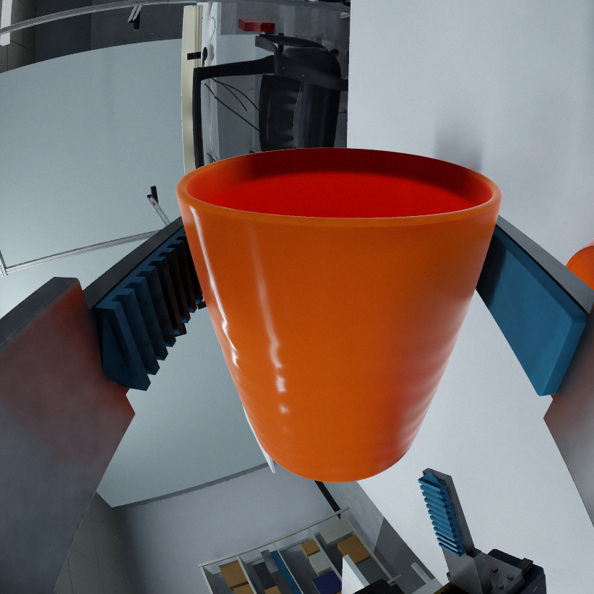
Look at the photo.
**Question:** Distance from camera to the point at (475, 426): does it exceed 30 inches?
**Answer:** Nope.

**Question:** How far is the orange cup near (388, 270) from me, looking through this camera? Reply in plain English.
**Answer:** The depth of the orange cup near (388, 270) is 1.8 inches.

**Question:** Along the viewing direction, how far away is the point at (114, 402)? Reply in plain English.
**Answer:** The camera sees the point at (114, 402) at a depth of 2.0 inches.

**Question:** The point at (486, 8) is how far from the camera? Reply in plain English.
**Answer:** From the viewpoint of this photo, the point at (486, 8) is 7.9 inches away.

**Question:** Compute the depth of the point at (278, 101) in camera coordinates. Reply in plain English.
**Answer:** In this image, the depth of the point at (278, 101) is roughly 40.8 inches.

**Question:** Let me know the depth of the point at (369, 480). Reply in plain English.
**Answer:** The point at (369, 480) lies at roughly 29.7 inches from the camera.

